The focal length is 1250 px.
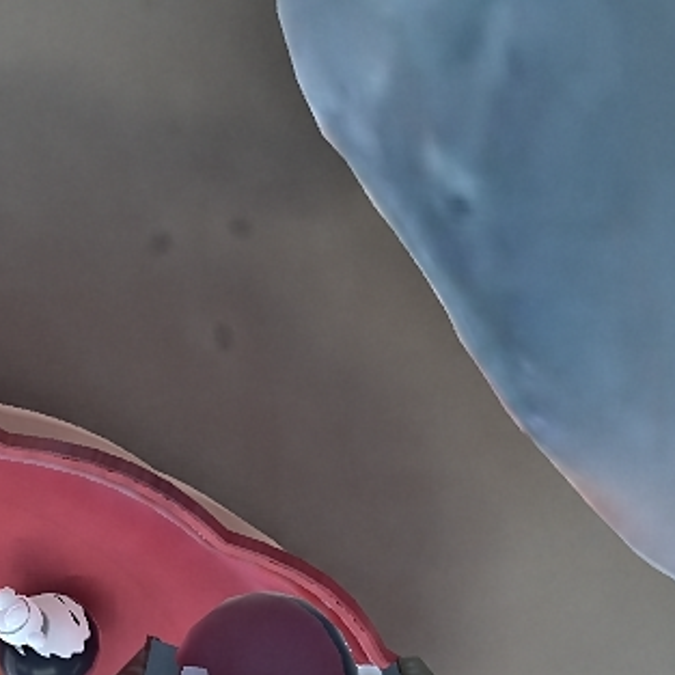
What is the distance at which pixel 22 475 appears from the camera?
0.722 ft

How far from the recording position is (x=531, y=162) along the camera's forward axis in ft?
0.443

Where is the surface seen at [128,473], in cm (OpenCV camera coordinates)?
(-2.7, 1.7, 15.9)

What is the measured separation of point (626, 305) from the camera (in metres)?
0.144

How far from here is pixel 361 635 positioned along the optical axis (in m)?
0.176

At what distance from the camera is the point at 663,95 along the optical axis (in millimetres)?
127

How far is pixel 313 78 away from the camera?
0.493ft

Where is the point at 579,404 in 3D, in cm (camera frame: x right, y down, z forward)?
(3.0, 0.8, 15.8)

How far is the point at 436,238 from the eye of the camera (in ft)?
0.493

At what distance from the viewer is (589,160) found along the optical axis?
13.3 centimetres

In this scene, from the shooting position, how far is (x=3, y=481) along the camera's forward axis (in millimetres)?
222
